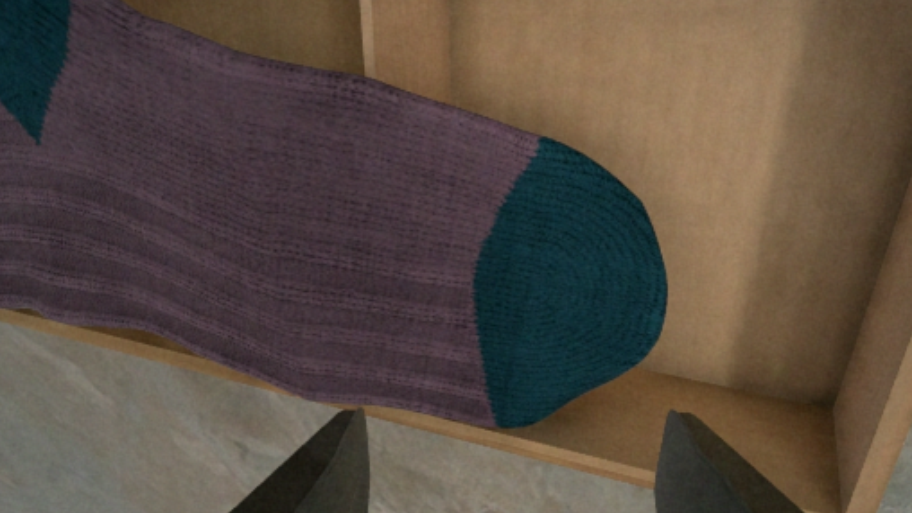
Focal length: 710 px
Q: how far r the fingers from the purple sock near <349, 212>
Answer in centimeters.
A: 7.3
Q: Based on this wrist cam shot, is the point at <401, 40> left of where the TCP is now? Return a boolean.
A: true
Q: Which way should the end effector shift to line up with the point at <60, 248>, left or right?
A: left
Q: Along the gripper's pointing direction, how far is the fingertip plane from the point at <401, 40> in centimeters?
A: 8.3
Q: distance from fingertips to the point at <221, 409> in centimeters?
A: 21.1
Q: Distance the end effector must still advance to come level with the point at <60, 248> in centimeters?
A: 8.9
